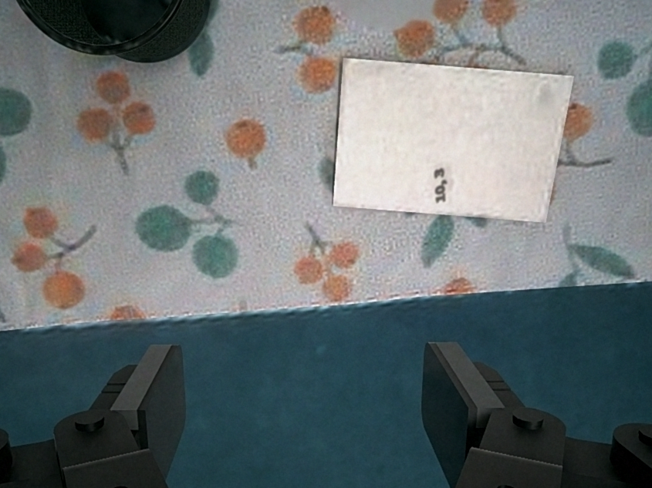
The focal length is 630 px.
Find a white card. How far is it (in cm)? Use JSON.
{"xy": [479, 125], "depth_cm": 40.0}
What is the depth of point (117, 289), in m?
0.441
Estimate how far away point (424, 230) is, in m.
0.424
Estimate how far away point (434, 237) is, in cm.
42.5
